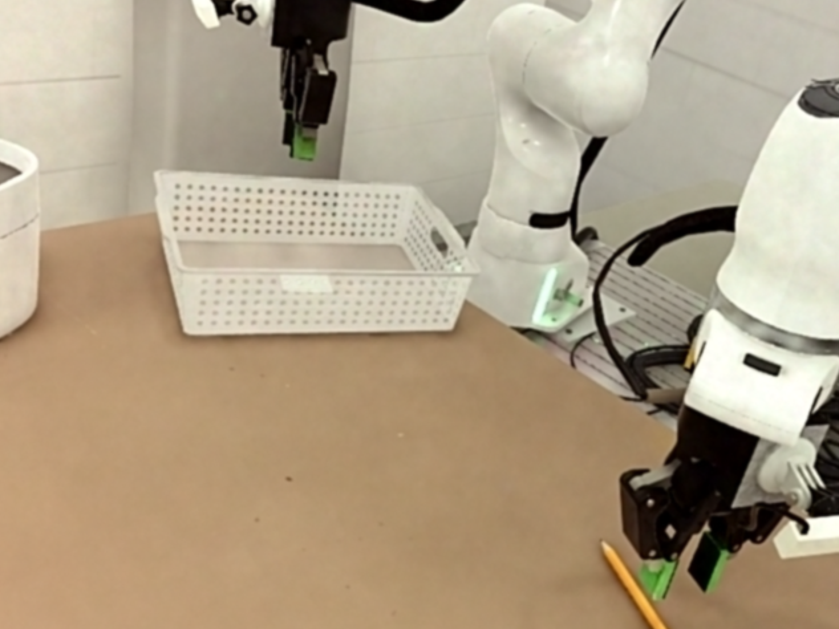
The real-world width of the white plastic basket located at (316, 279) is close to 299 mm.
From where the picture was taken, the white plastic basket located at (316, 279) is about 924 mm away.
